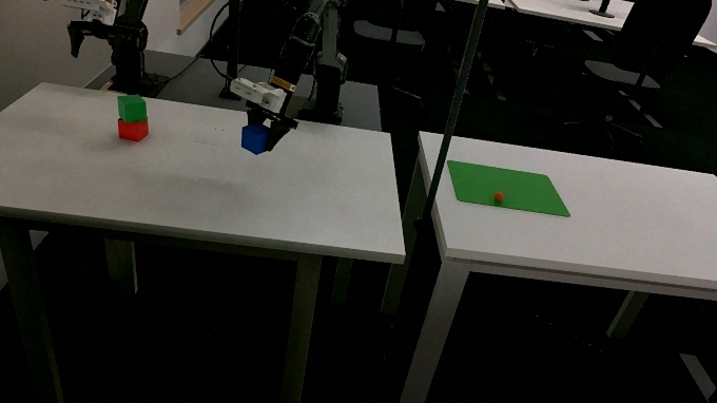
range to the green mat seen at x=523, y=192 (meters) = 1.4
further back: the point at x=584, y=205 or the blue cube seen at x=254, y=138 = point at x=584, y=205
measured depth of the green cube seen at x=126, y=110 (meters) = 1.3
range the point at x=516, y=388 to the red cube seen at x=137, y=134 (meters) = 1.4
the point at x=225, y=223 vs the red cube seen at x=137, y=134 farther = red cube seen at x=137, y=134
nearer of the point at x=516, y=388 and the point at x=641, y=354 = point at x=516, y=388
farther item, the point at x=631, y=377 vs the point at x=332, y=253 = point at x=631, y=377
